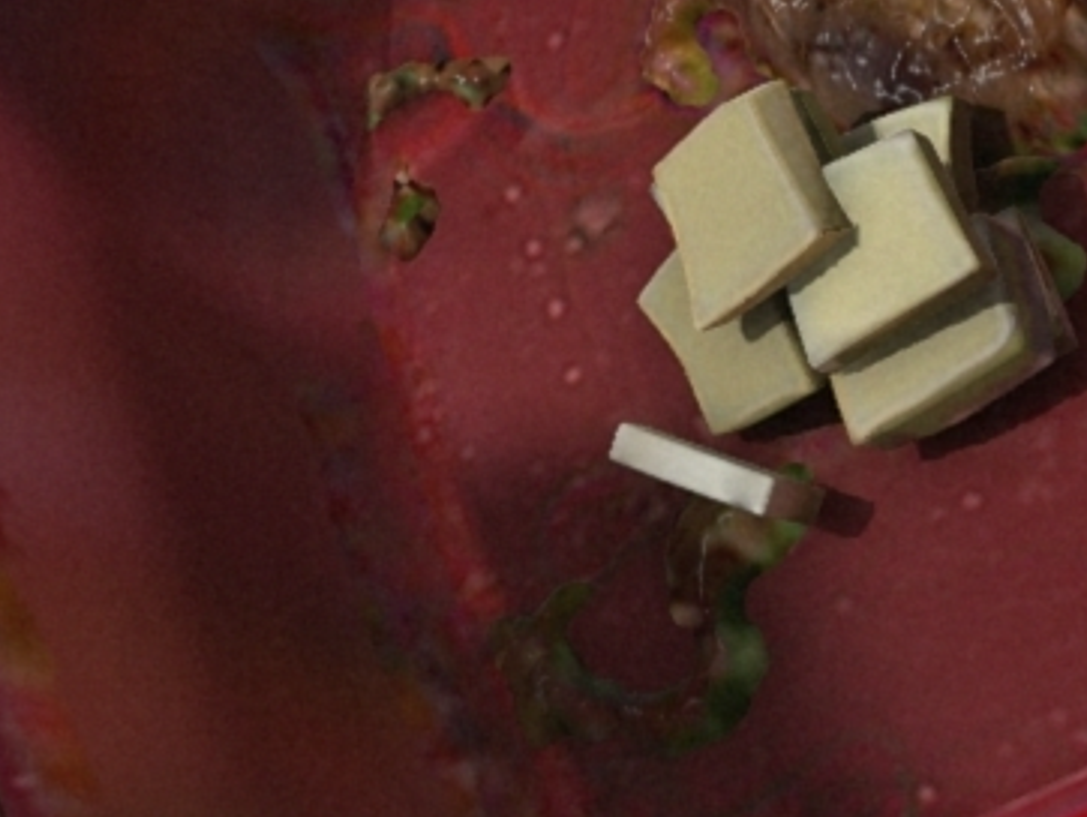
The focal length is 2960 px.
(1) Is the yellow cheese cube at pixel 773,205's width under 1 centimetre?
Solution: no
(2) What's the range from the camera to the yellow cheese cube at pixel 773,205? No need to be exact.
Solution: approx. 45 centimetres
